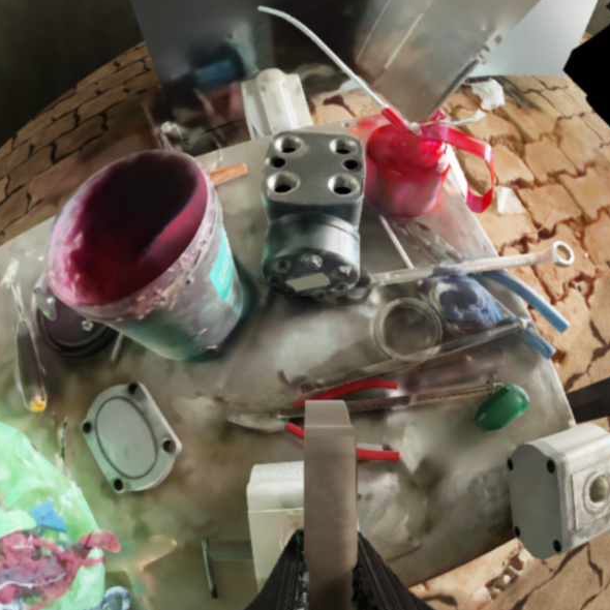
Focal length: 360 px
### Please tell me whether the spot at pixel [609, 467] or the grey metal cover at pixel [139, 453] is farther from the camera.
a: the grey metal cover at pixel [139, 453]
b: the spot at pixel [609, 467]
a

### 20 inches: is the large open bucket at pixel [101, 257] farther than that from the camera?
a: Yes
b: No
b

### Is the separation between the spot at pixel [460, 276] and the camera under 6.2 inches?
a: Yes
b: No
b

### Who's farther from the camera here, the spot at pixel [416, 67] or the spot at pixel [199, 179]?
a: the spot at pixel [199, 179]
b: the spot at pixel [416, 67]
b

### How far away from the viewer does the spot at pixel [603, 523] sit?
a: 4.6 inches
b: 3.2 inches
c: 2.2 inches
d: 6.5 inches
d

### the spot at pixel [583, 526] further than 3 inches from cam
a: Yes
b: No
a

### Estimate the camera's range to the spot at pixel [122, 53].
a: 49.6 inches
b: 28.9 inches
a

